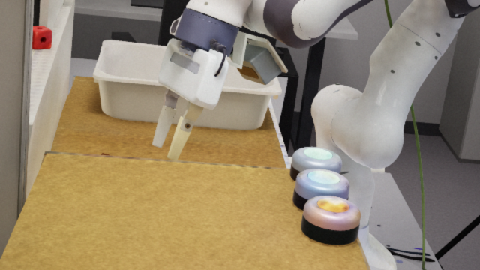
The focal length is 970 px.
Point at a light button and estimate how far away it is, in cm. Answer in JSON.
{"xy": [339, 233], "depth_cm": 118.6}
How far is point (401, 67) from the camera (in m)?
1.755
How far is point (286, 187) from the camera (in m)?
1.335
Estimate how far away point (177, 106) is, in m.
2.095
